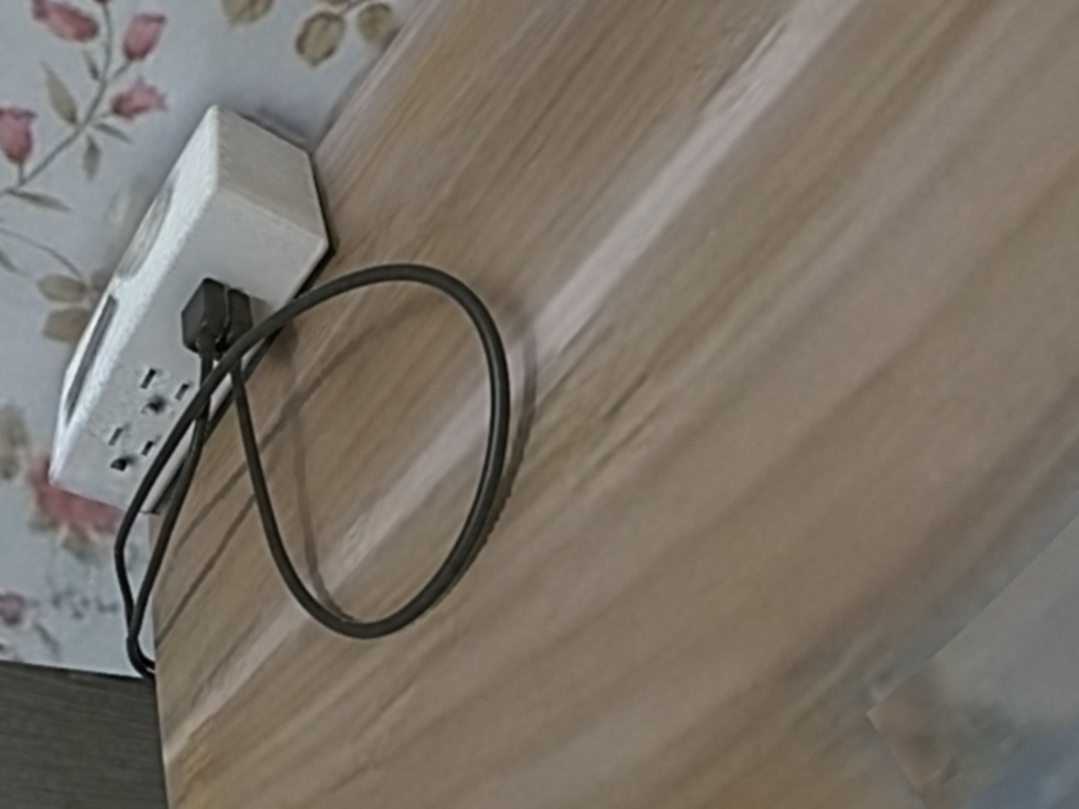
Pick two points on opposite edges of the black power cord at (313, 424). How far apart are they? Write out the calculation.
True size ≈ 7.6 cm
Endpoints: (308, 612), (318, 286)
Size in pixels = √((318 - 308)² + (612 - 286)²) = 326 px
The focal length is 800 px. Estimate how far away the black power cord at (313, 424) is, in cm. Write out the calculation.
Depth = focal length · true size / size in pixels = 800 · 7.6 / 326 = 18.7 cm
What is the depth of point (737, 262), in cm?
12.6
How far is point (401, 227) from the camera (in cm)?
21.9
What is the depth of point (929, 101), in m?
0.106
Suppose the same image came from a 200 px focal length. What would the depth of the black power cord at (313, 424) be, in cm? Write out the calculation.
Depth = focal length · true size / size in pixels = 200 · 7.6 / 326 = 4.7 cm
